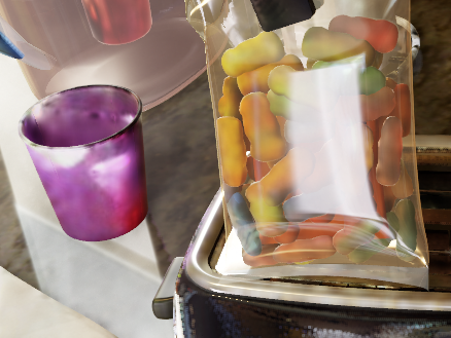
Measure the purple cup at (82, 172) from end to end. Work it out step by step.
Real size ~ 10.5 cm
Edge pixels: (78, 86), (86, 241)
Size in pixels = sqrt((86 - 78)**2 + (241 - 86)**2) = 155 px
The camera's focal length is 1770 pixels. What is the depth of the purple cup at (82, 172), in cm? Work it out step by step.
Distance from the camera = focal length * real size / size in pixels = 1770 * 10.5 / 155 = 119.9 cm
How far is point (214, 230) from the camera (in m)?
0.846
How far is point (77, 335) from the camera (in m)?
1.098
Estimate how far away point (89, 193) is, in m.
1.156
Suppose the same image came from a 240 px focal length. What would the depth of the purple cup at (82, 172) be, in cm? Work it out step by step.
Distance from the camera = focal length * real size / size in pixels = 240 * 10.5 / 155 = 16.3 cm
